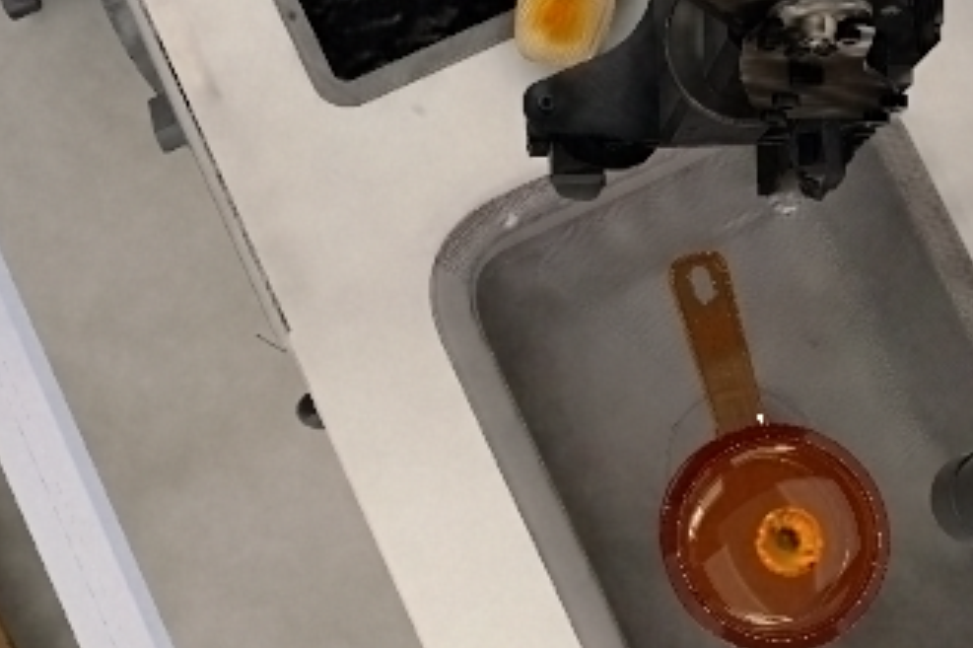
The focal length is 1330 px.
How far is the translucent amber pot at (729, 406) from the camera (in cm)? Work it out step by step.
Actual size ≈ 6.8 cm
Edges: (692, 254), (738, 428)
Size in the image = √((738 - 692)² + (428 - 254)²) = 180 px
Distance = focal length · actual size / size in the image = 1330 · 6.8 / 180 = 50.2 cm
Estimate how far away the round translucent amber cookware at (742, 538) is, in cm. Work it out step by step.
Actual size ≈ 8.5 cm
Edges: (662, 538), (890, 538)
Size in the image = 890 - 662 = 228 px
Distance = focal length · actual size / size in the image = 1330 · 8.5 / 228 = 49.6 cm
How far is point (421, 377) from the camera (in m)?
0.459
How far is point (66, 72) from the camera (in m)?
1.156
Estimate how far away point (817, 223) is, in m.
0.529
